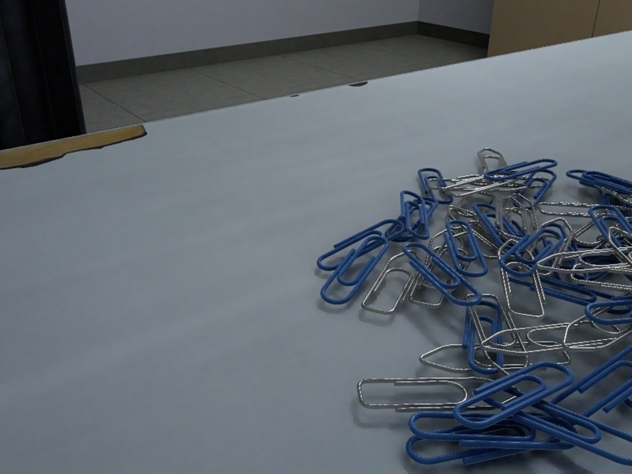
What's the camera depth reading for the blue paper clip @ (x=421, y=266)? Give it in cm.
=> Around 14.7 centimetres.
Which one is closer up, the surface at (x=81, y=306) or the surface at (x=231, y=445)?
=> The surface at (x=231, y=445).
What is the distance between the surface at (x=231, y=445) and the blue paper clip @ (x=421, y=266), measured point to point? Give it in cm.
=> Around 6.2 centimetres.
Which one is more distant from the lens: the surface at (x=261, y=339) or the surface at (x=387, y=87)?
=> The surface at (x=387, y=87).
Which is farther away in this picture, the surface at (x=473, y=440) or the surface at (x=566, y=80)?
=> The surface at (x=566, y=80).
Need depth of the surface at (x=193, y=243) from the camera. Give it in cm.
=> Around 17.2 centimetres.
